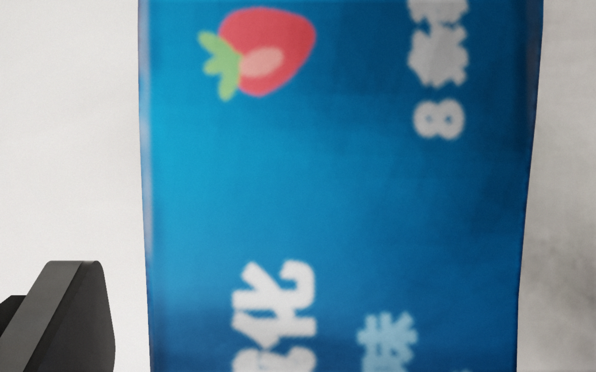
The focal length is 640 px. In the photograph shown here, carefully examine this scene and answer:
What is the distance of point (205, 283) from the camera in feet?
0.278

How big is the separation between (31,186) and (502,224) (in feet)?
0.564

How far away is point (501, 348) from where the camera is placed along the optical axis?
0.282ft

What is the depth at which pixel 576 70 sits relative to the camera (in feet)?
0.728

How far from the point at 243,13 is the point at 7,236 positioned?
16.4 cm

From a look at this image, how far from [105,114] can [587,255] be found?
171 millimetres

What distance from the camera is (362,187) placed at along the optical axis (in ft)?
0.279

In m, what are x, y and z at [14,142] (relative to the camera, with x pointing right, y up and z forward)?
(-0.093, 0.014, 0.211)

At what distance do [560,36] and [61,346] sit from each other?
199 mm

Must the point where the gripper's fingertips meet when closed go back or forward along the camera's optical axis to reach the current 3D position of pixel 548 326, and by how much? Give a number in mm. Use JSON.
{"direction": "forward", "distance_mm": 117}

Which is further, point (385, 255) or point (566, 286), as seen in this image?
point (566, 286)

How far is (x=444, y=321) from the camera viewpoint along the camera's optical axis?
8.6 centimetres

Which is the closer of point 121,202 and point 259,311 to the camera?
point 259,311

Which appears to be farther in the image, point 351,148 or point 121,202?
point 121,202

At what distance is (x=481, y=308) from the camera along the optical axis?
8.6 cm

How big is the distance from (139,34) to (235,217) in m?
0.027

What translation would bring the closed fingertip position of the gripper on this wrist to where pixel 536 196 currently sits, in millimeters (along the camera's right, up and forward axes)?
(72, 14, 117)

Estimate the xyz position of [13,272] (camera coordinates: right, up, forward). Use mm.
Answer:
(-96, -29, 216)

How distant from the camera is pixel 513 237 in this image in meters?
0.086

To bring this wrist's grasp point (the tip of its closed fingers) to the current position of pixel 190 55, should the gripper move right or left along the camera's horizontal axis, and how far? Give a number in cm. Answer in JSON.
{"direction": "left", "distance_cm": 2.5}

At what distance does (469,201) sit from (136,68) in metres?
0.152

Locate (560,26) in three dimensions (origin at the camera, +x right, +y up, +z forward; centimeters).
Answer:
(9.1, 5.5, 22.2)

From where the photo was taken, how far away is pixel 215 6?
84 millimetres

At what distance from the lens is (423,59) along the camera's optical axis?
85 millimetres

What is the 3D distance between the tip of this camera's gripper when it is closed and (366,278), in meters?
0.021
